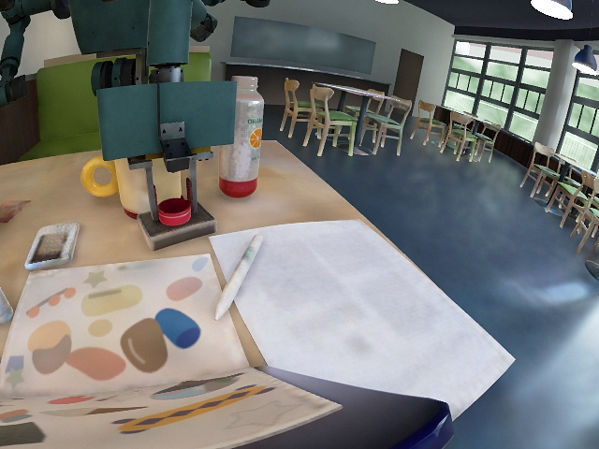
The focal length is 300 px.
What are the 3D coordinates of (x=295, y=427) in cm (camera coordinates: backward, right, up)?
(-6.9, -0.1, -5.6)

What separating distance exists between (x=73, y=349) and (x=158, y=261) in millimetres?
135

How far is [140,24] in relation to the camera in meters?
0.551

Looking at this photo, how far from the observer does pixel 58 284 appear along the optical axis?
23.0cm

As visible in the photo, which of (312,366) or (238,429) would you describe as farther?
(312,366)

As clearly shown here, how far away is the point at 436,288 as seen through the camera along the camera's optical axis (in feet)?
1.037

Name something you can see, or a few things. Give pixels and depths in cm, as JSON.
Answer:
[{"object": "reddish-brown square", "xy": [7, 215], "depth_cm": 30.8}, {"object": "dark rectangular block", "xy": [169, 237], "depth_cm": 31.6}, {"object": "white pen", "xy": [230, 287], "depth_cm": 26.3}]

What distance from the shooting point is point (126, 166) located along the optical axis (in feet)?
1.065

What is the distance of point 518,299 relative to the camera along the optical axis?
4.709 feet

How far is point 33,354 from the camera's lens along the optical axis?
15.9 cm

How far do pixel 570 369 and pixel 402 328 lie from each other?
1635mm

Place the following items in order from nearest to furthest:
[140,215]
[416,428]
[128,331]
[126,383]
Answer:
[416,428] → [126,383] → [128,331] → [140,215]

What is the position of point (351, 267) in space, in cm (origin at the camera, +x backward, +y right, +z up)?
(-33.3, 5.9, -5.0)

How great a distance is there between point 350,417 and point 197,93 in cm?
30.7

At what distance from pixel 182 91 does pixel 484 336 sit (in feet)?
1.323

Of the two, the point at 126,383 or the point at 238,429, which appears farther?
the point at 126,383

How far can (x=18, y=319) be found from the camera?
0.588 ft

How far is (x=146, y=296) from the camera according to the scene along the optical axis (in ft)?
0.813
